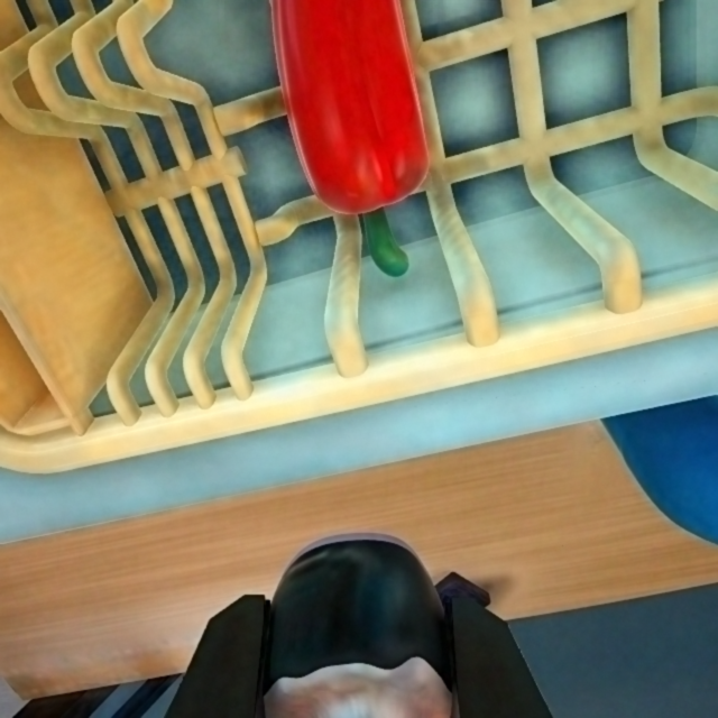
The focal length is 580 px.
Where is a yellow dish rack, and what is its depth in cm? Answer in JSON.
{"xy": [61, 296], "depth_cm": 11.5}
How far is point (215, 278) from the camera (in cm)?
16.3
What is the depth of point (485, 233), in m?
0.148
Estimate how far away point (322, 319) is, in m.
0.136
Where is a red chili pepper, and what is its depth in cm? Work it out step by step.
Pixel: (349, 107)
Opposite edges: (296, 145), (422, 122)
Span in pixels = sqrt((422 - 296)^2 + (145 - 122)^2) = 128 px
Real span: about 2.6 cm
Depth = focal length * real span / span in pixels = 580 * 2.6 / 128 = 11.8 cm
